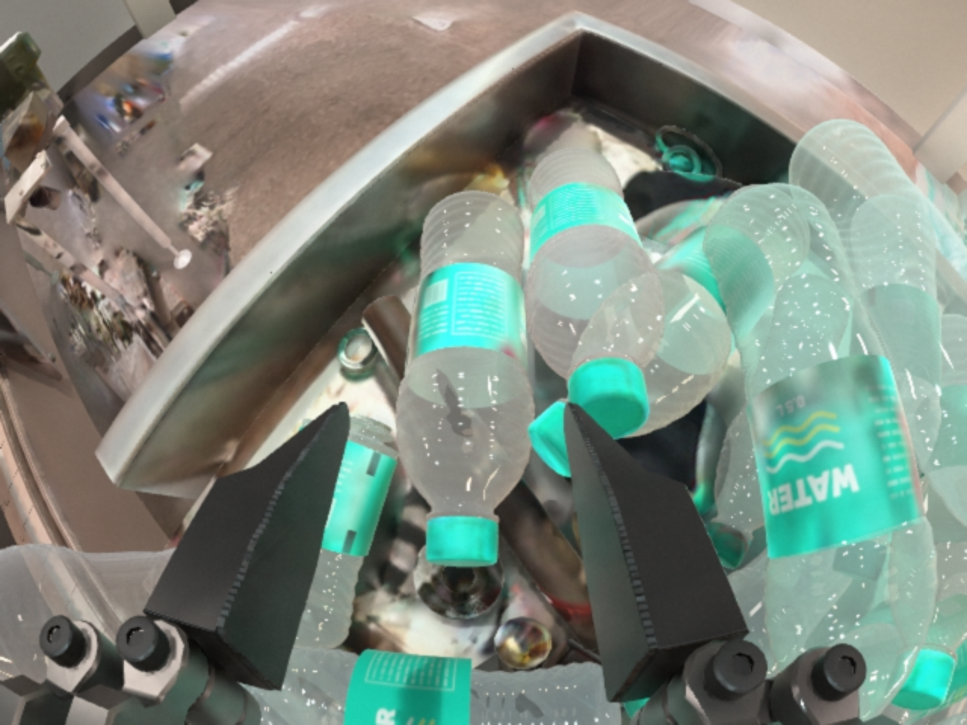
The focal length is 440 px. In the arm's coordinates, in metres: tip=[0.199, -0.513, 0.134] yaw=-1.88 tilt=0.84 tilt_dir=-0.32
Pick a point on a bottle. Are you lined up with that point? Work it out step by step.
Bottle: pixel (464, 431)
Where the gripper would land if it went straight down: (467, 456)
Error right in the image ~ -0.001 m
Error up in the image ~ 0.010 m
Image right, in the arm's axes = (cos(yaw), sin(yaw)) = (cos(-1.88), sin(-1.88)) = (-0.304, -0.953)
Image up, in the arm's axes = (-sin(yaw), cos(yaw)) = (0.953, -0.304)
Move = error right * image right + error up * image up = -0.001 * (-0.304, -0.953) + 0.010 * (0.953, -0.304) = (0.010, -0.002) m
Target = tip + move = (0.199, -0.513) + (0.010, -0.002) = (0.209, -0.515) m
Distance to move = sqrt(0.010**2 + (-0.002)**2) = 0.010 m
Lined up (within 0.02 m)? 0.010 < 0.02, so yes
